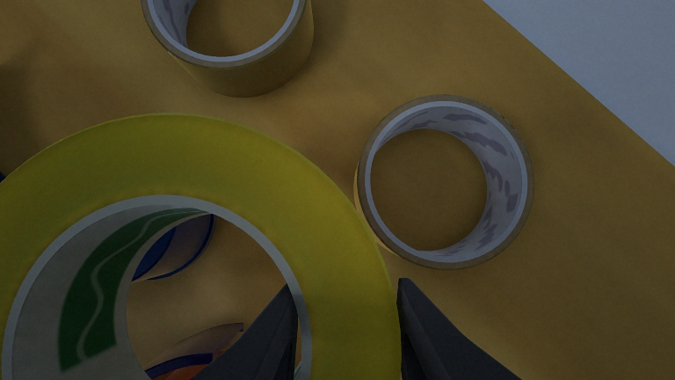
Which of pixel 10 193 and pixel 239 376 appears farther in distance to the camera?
pixel 10 193

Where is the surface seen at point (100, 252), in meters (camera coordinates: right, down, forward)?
(-0.078, 0.021, 0.122)

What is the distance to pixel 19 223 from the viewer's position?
4.03 inches

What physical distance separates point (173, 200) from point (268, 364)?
0.053 m

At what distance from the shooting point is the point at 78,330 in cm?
12.4

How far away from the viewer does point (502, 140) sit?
196 mm

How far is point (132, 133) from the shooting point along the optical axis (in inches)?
4.13

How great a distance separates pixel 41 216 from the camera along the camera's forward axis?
0.337 ft

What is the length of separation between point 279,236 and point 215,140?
0.106 ft

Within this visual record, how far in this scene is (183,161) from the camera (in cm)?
10.4

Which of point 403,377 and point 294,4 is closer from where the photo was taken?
point 403,377

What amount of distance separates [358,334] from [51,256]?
8.6 cm

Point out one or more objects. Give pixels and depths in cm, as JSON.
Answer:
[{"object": "tape roll", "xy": [497, 158], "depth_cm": 21.2}]

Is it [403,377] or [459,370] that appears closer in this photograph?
[459,370]

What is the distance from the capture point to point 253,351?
72mm

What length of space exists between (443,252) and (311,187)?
0.136m

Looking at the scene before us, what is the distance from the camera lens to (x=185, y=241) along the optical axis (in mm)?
198

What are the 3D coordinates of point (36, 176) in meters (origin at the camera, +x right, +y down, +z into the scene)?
(-0.084, -0.004, 0.104)
